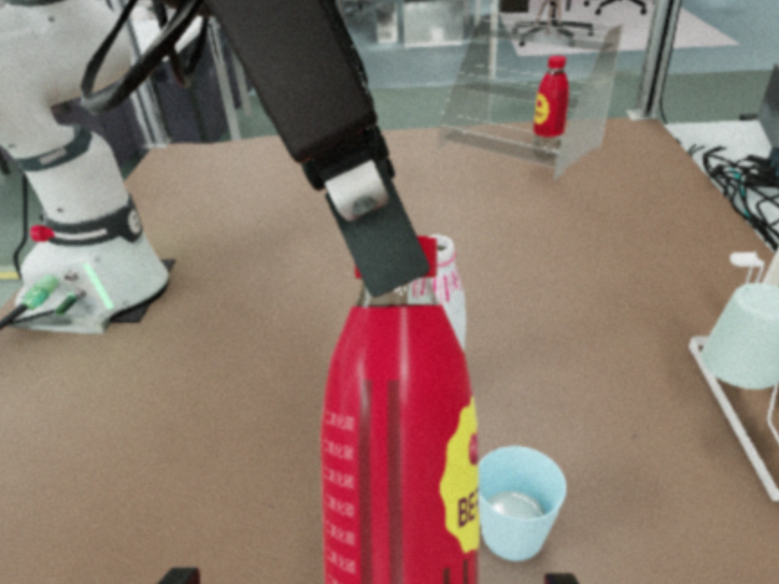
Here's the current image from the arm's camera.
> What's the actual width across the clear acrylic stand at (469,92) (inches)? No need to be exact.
12 inches
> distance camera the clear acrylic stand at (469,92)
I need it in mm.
1278 millimeters
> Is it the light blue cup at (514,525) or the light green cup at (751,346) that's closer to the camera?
The light blue cup
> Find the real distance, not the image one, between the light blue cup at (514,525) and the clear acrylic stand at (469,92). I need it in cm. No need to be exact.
105 centimeters
